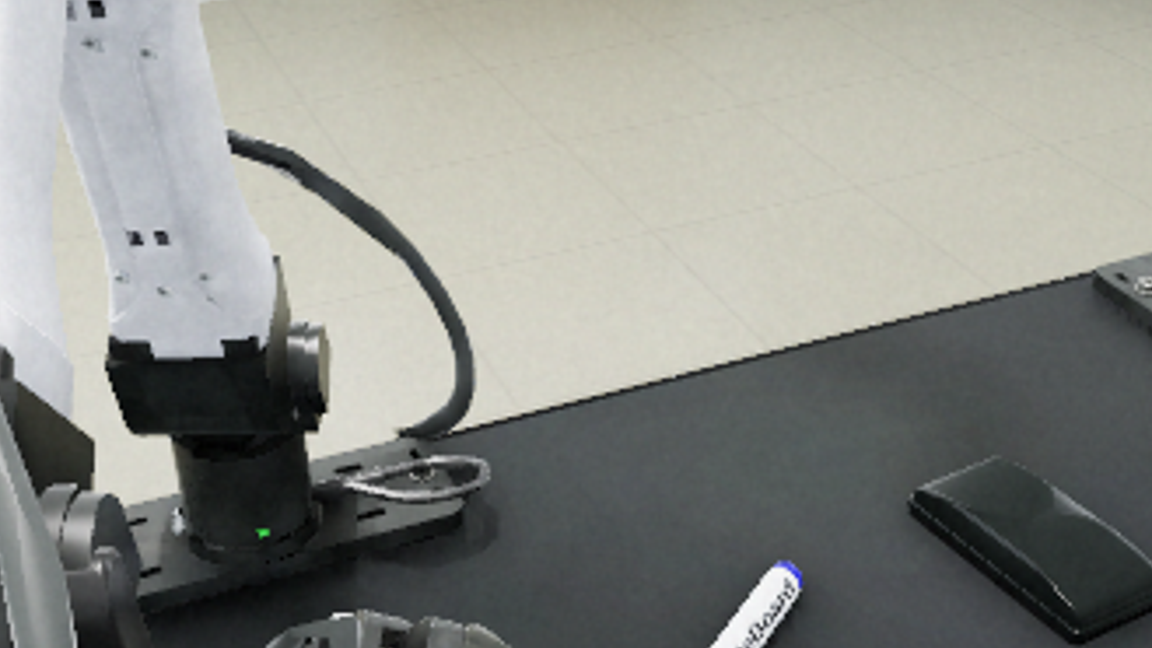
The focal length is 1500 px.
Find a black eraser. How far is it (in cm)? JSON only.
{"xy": [1076, 572], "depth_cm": 66.0}
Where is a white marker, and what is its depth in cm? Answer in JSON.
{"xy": [772, 604], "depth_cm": 66.0}
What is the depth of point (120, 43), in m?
0.491
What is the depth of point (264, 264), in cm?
61.6
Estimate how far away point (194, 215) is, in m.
0.551
